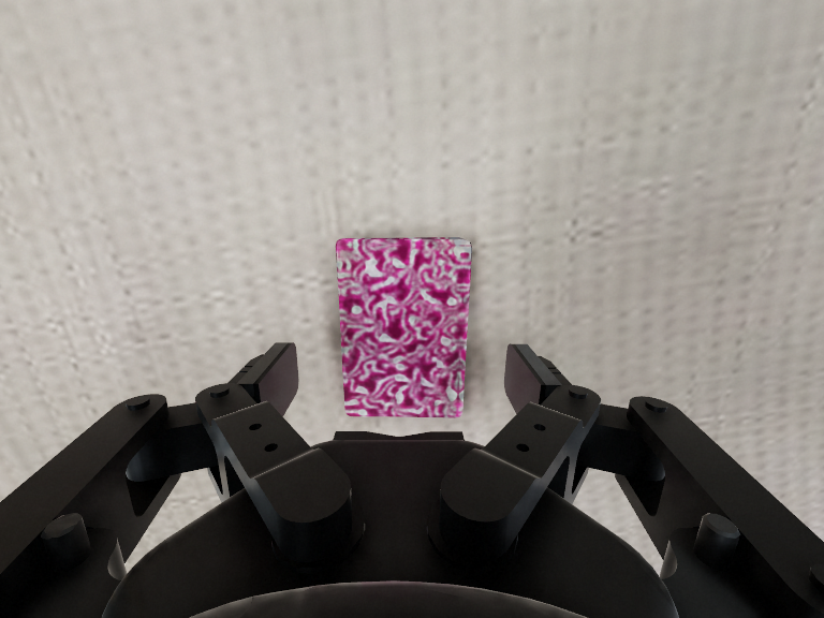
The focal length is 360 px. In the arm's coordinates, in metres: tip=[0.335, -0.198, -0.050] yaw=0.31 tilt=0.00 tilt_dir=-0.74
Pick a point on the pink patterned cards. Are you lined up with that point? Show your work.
Pink patterned cards: pixel (418, 296)
Going straight down, the gripper lands at: (402, 344)
Gap right in the picture ≈ 0.007 m
Gap up in the picture ≈ 0.023 m
Picture right, in the arm's axes = (cos(yaw), sin(yaw)) = (cos(0.31), sin(0.31)) = (0.952, 0.305)
Picture up, in the arm's axes = (-sin(yaw), cos(yaw)) = (-0.305, 0.952)
Move = gap right × picture right + gap up × picture up = 0.007 × (0.952, 0.305) + 0.023 × (-0.305, 0.952) = (0.000, 0.024) m
Target = tip + move = (0.335, -0.198) + (0.000, 0.024) = (0.335, -0.174) m
Length of the move = √(0.000² + 0.024²) = 0.024 m
Lined up (within 0.02 m)? 0.024 ≥ 0.02, so no
